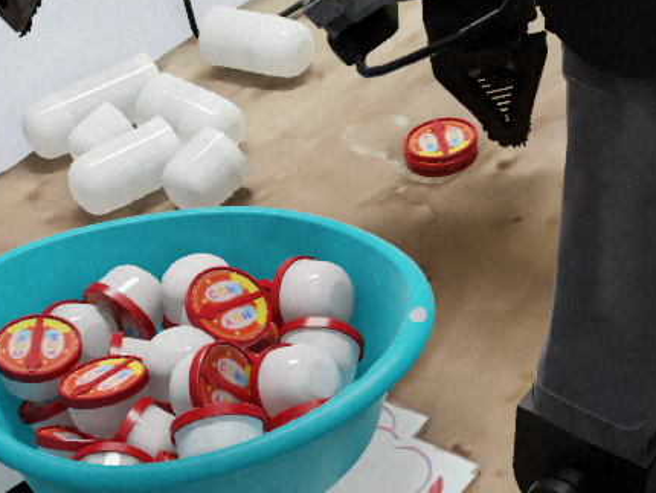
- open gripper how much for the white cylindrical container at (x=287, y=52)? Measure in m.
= 0.04
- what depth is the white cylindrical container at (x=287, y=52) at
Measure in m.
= 1.33
